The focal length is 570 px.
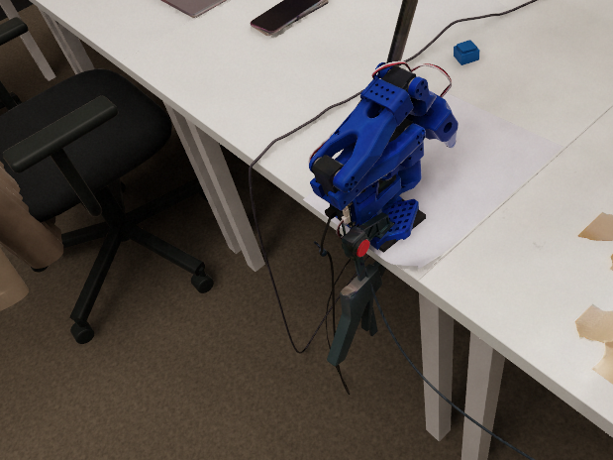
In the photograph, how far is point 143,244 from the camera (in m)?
1.700

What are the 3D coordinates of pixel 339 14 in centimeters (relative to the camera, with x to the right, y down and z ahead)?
(6.4, -42.4, 113.1)

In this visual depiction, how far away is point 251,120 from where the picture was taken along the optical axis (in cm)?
96.3

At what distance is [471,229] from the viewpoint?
0.736m

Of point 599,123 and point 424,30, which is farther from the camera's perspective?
point 424,30

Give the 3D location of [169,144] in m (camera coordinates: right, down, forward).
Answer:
(-0.516, -0.323, 2.168)

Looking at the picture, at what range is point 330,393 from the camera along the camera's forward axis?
4.650ft

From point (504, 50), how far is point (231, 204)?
0.779 metres

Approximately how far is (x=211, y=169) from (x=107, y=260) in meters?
0.513

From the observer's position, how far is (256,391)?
4.775 feet

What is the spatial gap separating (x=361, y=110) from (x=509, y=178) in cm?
25.2

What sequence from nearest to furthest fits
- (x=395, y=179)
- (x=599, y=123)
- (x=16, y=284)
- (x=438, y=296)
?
(x=438, y=296), (x=395, y=179), (x=599, y=123), (x=16, y=284)

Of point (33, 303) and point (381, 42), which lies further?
point (33, 303)

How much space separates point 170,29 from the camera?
121.3 cm

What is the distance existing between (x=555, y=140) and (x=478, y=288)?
278mm

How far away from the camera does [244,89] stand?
1.024m

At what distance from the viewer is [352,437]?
4.388 feet
